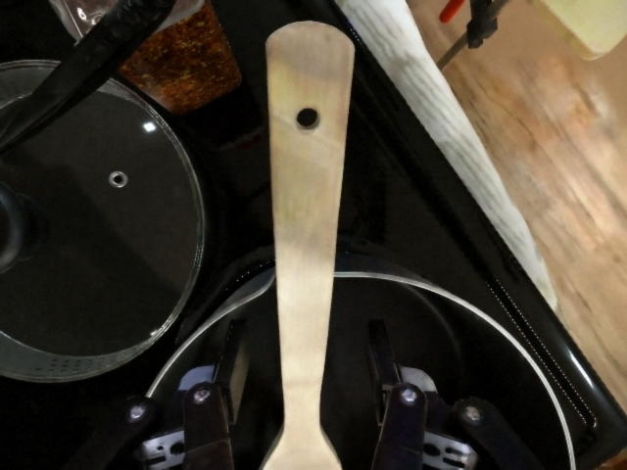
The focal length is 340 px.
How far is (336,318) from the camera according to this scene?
0.777 ft

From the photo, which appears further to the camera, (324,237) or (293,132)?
(324,237)

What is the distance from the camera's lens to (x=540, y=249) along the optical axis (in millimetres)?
1171

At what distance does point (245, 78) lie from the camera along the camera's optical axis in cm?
24.6

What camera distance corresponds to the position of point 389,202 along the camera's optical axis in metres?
0.251

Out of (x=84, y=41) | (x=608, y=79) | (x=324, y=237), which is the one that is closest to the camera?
(x=84, y=41)

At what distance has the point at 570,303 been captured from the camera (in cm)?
118.2

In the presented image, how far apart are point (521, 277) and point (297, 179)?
21.4cm

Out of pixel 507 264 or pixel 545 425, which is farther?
pixel 507 264

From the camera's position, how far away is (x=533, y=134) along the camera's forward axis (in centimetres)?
115.0

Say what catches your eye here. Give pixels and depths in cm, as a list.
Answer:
- wooden spoon (306, 64): 9.4 cm

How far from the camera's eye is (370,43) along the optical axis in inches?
12.25

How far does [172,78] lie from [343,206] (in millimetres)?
135

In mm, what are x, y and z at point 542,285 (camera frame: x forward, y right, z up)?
(316, 214, -47)

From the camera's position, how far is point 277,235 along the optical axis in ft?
0.404

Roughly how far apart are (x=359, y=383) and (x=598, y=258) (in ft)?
4.385

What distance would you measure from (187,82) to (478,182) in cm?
25.7

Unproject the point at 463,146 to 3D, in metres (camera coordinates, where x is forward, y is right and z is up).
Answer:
(0.310, 0.138, 0.081)
